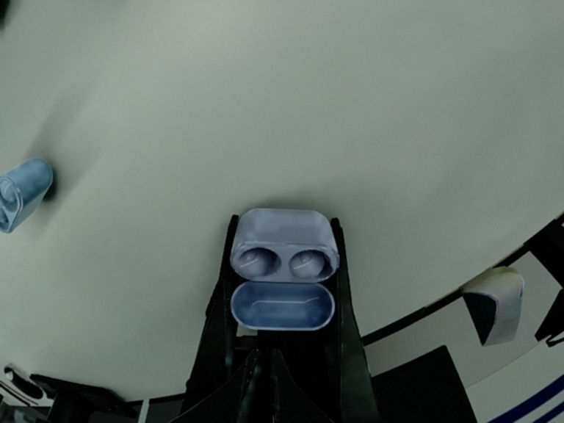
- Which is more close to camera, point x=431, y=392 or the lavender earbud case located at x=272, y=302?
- The lavender earbud case located at x=272, y=302.
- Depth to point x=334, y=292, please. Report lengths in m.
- About 0.126 m.
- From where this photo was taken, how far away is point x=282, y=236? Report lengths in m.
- About 0.113 m.
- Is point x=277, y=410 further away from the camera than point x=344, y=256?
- No.
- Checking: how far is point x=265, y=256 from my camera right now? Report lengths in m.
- About 0.114 m.
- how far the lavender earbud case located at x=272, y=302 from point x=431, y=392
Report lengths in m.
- About 0.673 m.
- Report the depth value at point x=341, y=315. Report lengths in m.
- About 0.117 m.
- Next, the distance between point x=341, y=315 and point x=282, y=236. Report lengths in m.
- About 0.044 m.
